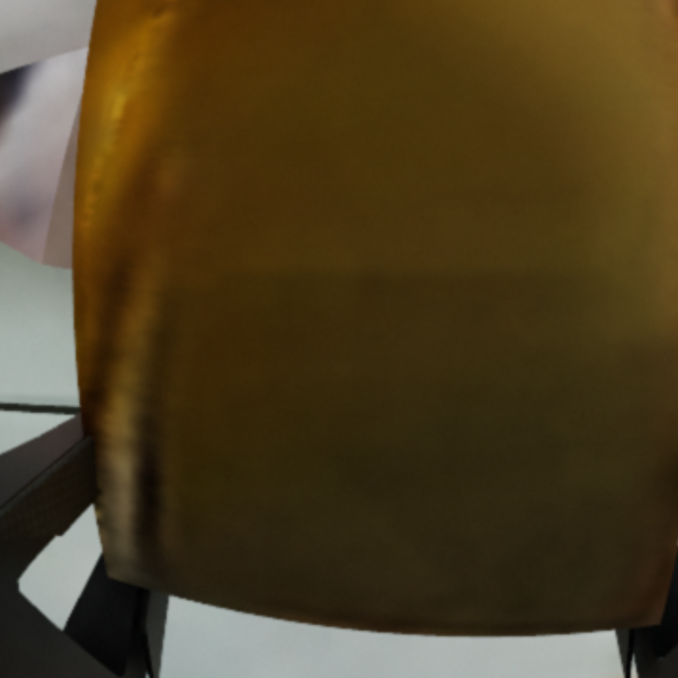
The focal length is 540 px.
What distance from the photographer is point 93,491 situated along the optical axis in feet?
0.237

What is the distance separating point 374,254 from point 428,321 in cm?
1.1

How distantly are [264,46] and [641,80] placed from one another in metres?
0.057

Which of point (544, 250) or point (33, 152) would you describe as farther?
point (33, 152)

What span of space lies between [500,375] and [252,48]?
0.058 meters

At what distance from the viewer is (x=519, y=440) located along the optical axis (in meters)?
0.065

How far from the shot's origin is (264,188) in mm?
70

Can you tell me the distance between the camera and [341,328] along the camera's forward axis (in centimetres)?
6.8

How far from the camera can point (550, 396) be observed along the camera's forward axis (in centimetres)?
6.4

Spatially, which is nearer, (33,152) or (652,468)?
(652,468)

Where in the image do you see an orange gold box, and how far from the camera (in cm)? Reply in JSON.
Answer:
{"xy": [461, 213], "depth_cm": 6.6}

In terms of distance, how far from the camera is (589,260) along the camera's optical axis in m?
0.064

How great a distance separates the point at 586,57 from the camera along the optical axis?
64mm

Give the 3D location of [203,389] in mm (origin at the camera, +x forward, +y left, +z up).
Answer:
(71, 18, -7)

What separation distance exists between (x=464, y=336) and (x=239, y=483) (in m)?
0.035

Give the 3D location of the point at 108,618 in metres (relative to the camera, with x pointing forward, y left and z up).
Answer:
(0.083, 0.041, -0.051)

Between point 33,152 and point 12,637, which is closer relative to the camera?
point 12,637

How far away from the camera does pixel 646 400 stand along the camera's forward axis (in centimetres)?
6.2
